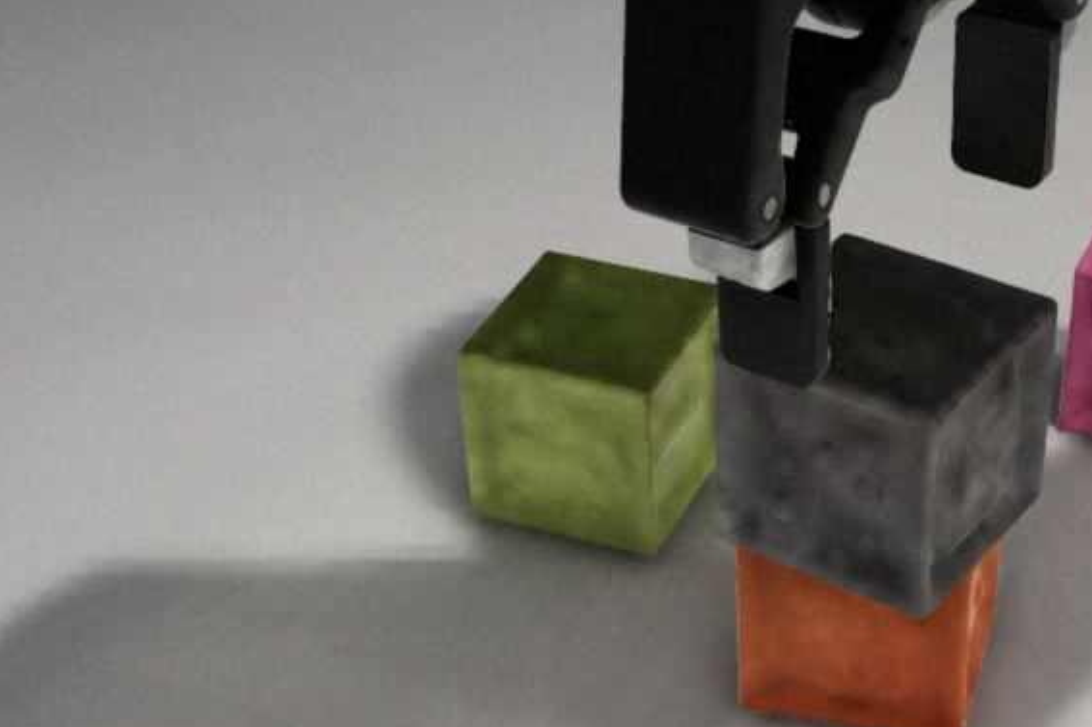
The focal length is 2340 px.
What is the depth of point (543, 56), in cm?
83.3
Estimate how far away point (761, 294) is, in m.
0.443
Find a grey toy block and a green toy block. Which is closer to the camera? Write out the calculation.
Grey toy block: at (946, 430), depth ≈ 48.5 cm
Green toy block: at (572, 425), depth ≈ 60.0 cm
Depths: 48.5 < 60.0
Closer to the camera: grey toy block
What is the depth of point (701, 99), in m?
0.394
